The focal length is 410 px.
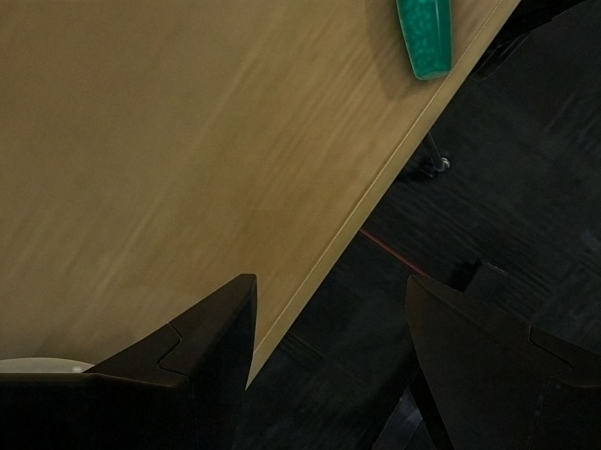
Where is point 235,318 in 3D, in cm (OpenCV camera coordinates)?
(-1.2, 1.8, 7.8)

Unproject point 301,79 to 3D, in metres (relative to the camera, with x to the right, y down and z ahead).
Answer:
(0.001, -0.071, 0.199)

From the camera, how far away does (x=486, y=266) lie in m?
0.940

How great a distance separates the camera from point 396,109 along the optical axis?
7.75 inches

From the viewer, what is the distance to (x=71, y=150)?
210 millimetres

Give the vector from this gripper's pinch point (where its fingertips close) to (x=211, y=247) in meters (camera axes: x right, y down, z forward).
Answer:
(-0.054, -0.007, 0.101)

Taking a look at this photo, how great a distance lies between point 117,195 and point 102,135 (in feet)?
0.104

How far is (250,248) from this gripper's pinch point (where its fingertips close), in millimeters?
105

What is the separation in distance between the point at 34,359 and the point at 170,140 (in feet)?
0.379

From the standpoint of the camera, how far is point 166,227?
8.25 inches

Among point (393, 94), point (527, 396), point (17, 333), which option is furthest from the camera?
point (17, 333)

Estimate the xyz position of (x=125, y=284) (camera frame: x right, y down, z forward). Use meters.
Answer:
(-0.092, 0.031, 0.214)

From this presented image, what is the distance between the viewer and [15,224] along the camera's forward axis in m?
0.216

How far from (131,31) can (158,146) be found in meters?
0.059

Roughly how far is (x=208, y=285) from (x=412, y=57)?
0.481ft

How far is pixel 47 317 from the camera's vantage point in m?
0.218

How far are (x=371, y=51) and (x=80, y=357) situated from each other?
218 mm

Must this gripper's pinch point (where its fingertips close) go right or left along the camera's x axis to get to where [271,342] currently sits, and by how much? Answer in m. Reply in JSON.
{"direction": "left", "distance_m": 0.024}

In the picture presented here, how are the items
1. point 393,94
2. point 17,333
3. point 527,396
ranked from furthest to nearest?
point 17,333 > point 393,94 > point 527,396

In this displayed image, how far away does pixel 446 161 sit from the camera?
0.922 metres

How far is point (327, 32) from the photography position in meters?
0.197

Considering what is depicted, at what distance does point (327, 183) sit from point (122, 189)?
10.6 cm

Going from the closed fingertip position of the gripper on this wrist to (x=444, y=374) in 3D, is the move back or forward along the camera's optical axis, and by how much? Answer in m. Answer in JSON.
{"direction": "back", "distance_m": 0.023}

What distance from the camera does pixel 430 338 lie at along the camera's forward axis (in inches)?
3.56

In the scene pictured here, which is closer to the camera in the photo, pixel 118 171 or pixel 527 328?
pixel 527 328

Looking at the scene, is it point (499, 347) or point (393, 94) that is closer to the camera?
point (499, 347)

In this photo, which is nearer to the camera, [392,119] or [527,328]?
[527,328]
